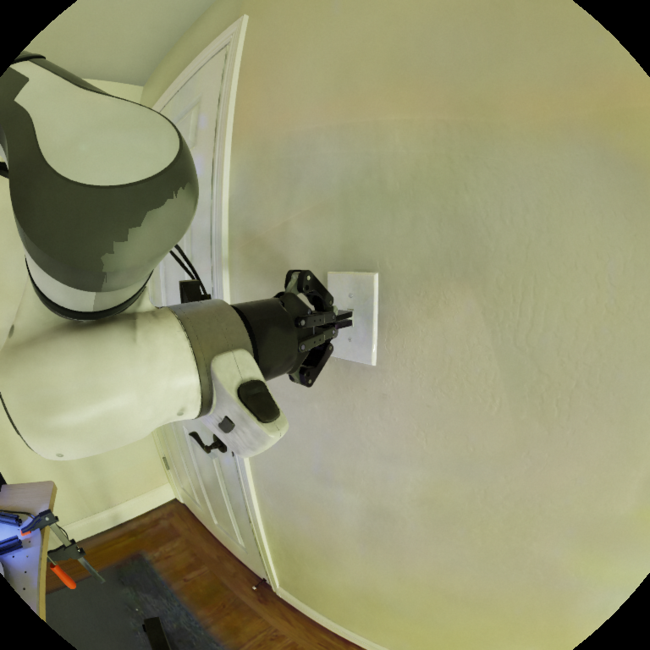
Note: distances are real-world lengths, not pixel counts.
[request] Quick check: how far is the spot at (406, 608) from the spot at (111, 366)? Reply in plain English.
[reply] Just about 80.7cm.
[request] Work out how far the spot at (344, 414) is from the camera's viewpoint. Reply in plain English.
[reply] Approximately 42.8cm.
[request] Checking: how far is the spot at (111, 366) from my camera right now? Reply in plain English.
[reply] Looks like 12.1cm.
[request] How far off is the spot at (279, 282) from whoever took this picture? Reply in plain English.
[reply] Approximately 46.2cm.
[request] how far between the spot at (344, 414) and the spot at (525, 476)
Reply in plain English.
[reply] It comes to 28.8cm.
[request] distance from camera to the spot at (571, 476)? Reply in plain English.
[reply] Looks like 22.0cm.
